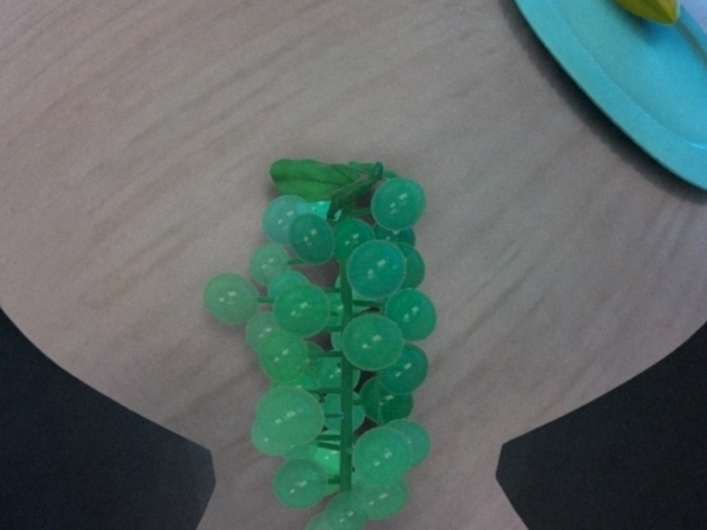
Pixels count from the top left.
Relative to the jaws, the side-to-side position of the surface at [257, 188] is 37 mm to the left.
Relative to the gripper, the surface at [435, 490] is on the right.
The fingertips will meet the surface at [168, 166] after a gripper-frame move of 79 mm to the left, 85 mm up and 80 mm forward.
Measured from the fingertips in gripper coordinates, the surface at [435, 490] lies 33 mm to the right, 41 mm down and 37 mm forward.
